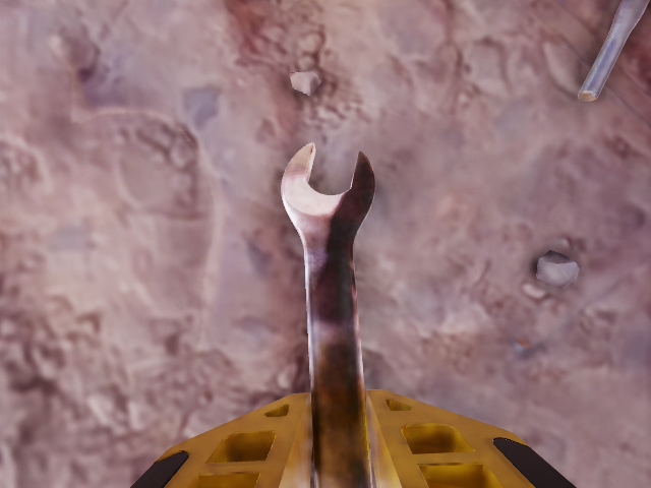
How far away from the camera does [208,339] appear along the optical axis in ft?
0.376

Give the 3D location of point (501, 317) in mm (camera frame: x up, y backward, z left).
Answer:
(-27, -113, -66)

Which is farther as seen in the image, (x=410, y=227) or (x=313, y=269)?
(x=410, y=227)

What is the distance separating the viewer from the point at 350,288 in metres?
0.089

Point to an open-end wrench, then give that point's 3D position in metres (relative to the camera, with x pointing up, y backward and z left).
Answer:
(344, 372), at (-0.036, -0.085, -0.005)

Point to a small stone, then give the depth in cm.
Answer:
(555, 264), 10.4 cm

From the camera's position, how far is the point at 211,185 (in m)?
0.121

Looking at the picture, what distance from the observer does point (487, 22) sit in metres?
0.116

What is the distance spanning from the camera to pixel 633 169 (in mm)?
110

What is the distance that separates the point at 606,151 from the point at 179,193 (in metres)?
0.162

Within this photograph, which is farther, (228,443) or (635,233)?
(635,233)

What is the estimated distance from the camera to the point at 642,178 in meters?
0.109

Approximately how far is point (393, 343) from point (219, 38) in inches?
5.29

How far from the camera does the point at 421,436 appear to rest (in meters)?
0.065

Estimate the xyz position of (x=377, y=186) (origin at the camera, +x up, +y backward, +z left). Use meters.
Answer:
(0.021, -0.113, -0.020)

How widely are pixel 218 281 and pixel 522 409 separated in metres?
0.118

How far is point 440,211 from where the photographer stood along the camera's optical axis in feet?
0.362

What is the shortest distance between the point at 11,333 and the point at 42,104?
92mm
